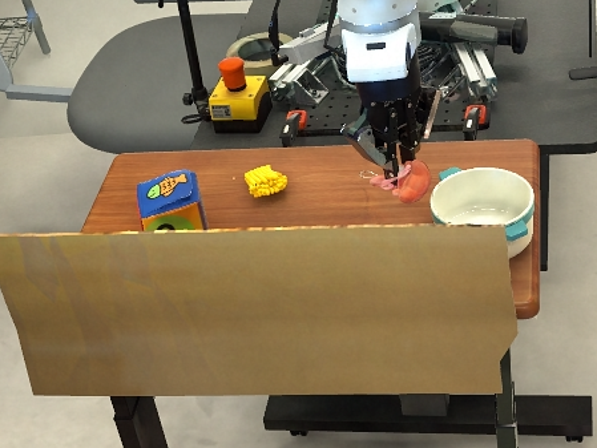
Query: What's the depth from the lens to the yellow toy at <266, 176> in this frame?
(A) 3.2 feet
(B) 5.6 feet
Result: (B) 5.6 feet
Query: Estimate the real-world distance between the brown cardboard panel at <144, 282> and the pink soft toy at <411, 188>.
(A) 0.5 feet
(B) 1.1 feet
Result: (B) 1.1 feet
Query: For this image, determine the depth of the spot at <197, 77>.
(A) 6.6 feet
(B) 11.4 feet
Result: (A) 6.6 feet
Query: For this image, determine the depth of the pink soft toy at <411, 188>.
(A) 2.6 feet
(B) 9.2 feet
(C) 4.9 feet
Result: (C) 4.9 feet
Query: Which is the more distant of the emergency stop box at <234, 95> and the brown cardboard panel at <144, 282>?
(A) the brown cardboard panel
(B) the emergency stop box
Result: (B) the emergency stop box
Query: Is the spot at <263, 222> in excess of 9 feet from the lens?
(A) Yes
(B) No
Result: (B) No
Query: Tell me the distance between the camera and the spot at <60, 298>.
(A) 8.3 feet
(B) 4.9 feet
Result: (B) 4.9 feet
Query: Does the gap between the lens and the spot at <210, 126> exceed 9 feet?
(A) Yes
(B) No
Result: (B) No
